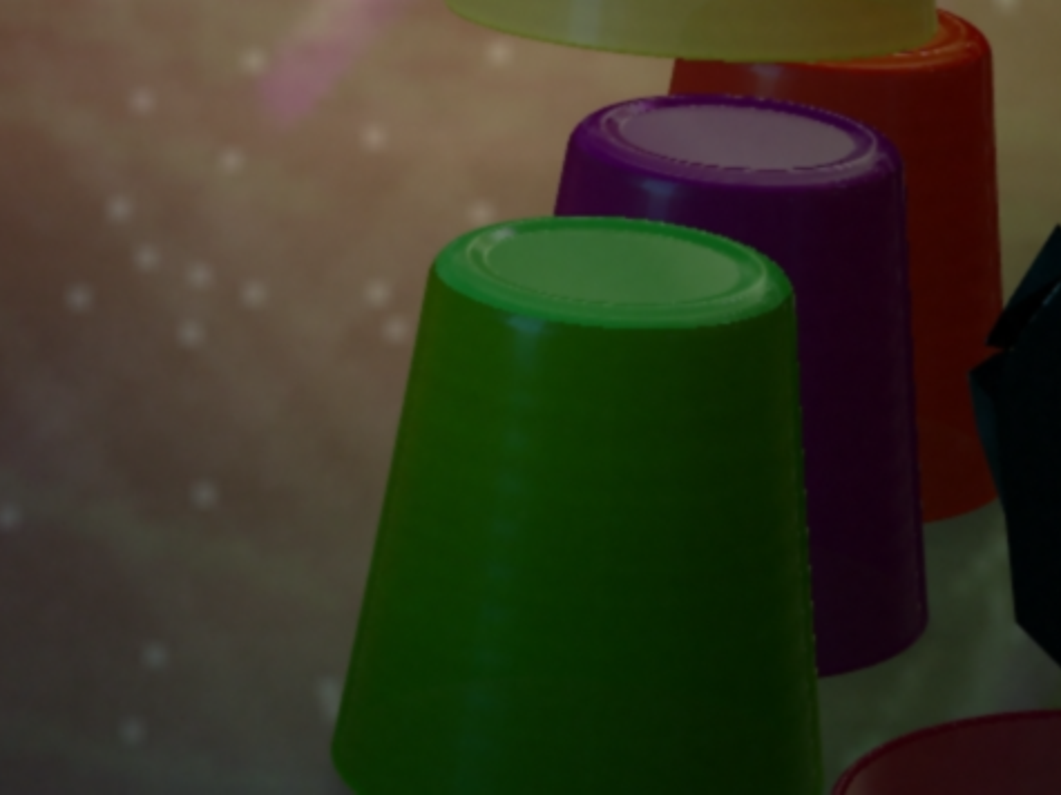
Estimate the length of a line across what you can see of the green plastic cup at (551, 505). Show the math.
Real size: about 6.5 cm
Endpoints: (382, 505), (806, 505)
Size in pixels = 806 - 382 = 424 px
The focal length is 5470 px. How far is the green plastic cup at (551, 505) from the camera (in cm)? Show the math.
Distance from the camera = focal length * real size / size in pixels = 5470 * 6.5 / 424 = 83.9 cm
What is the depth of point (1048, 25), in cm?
133.3
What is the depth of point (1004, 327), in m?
0.55
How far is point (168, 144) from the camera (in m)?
1.19
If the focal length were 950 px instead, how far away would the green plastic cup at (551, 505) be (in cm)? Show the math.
Distance from the camera = focal length * real size / size in pixels = 950 * 6.5 / 424 = 14.6 cm
